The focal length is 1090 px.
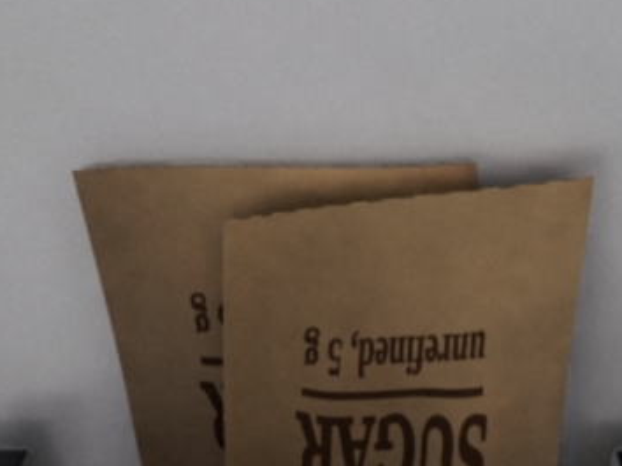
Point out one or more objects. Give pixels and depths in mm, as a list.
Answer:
- sugar packet (424,458): 108 mm

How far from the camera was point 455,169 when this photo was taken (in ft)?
0.335

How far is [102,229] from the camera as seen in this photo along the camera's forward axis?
0.108 m

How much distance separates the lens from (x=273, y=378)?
0.107m

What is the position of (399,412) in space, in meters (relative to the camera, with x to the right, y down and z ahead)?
(0.009, 0.017, 0.106)

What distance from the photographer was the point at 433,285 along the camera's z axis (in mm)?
101

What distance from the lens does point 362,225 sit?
99 millimetres

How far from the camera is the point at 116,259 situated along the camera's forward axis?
10.9 centimetres

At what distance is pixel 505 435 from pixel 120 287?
1.60 inches

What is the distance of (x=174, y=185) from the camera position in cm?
10.5

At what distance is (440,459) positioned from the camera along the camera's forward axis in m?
0.108

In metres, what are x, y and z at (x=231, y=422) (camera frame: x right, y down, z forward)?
(-0.008, 0.019, 0.110)

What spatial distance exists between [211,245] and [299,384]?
0.016 meters

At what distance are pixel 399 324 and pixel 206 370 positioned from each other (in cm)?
2.2
